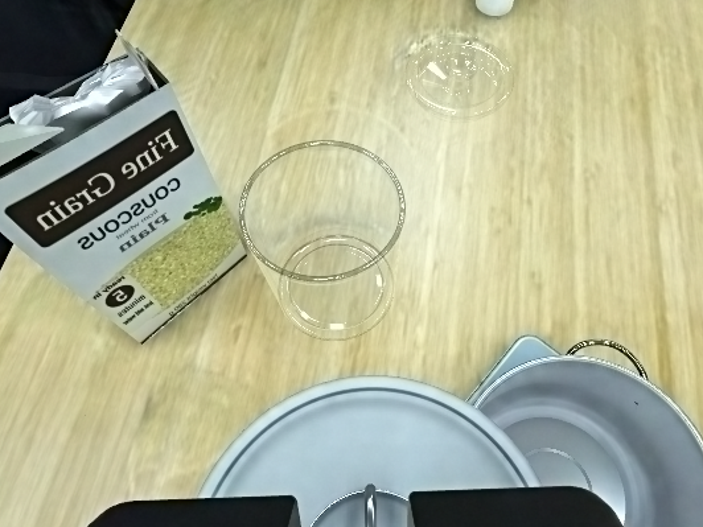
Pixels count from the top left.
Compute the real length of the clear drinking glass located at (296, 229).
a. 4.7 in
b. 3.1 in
a
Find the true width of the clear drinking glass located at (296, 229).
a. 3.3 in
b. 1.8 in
a
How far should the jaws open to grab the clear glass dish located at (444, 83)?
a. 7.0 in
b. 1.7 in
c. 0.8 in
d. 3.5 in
d
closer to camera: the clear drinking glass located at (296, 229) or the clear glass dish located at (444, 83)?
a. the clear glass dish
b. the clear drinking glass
b
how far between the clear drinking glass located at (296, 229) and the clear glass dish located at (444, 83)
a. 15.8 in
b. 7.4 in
b
